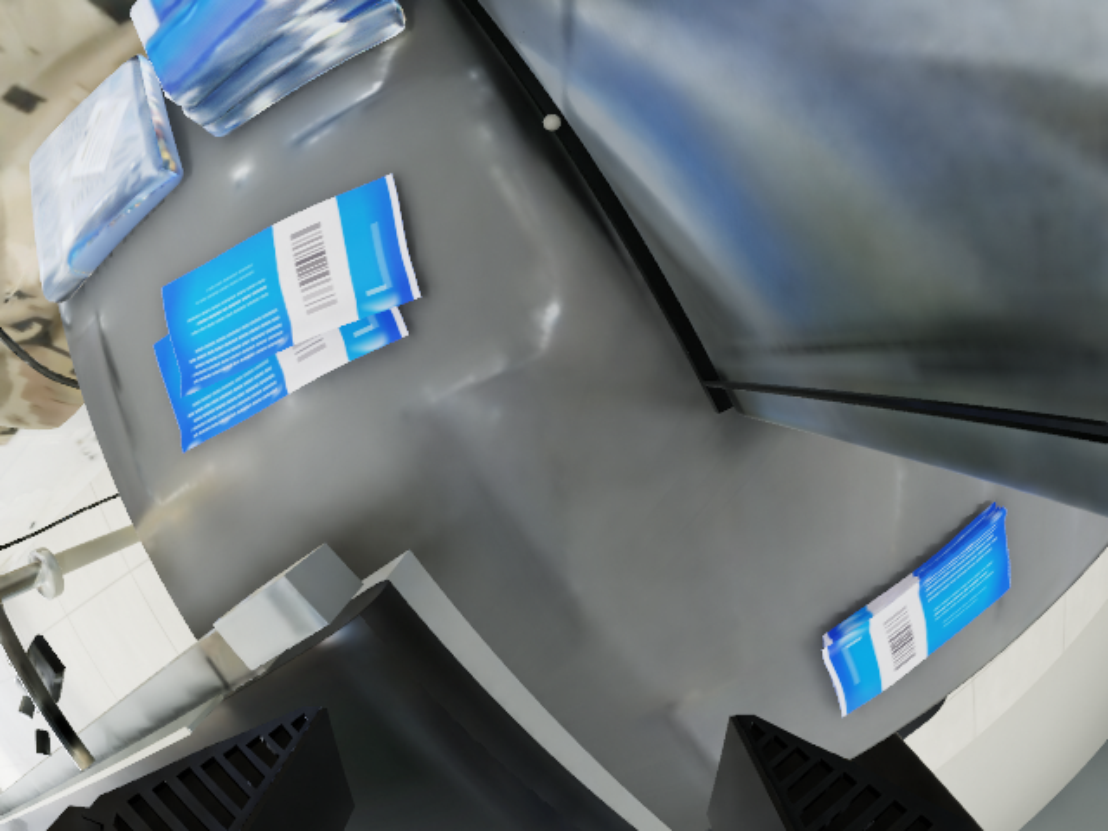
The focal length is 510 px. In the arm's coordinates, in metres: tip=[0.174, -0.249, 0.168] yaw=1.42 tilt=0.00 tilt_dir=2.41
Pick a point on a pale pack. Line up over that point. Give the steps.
Pale pack: pixel (118, 122)
Spot straight below the gripper: (541, 548)
Error right in the image ≈ -0.222 m
Error up in the image ≈ 0.208 m
Image right, in the arm's axes = (cos(yaw), sin(yaw)) = (cos(1.42), sin(1.42)) = (0.150, 0.989)
Image up, in the arm's axes = (-sin(yaw), cos(yaw)) = (-0.989, 0.150)
Move = error right × image right + error up × image up = -0.222 × (0.150, 0.989) + 0.208 × (-0.989, 0.150) = (-0.239, -0.188) m
Target = tip + move = (0.174, -0.249) + (-0.239, -0.188) = (-0.065, -0.437) m
Length of the move = √((-0.239)² + (-0.188)²) = 0.304 m
Lined up already (within 0.02 m)? 0.304 ≥ 0.02, so no
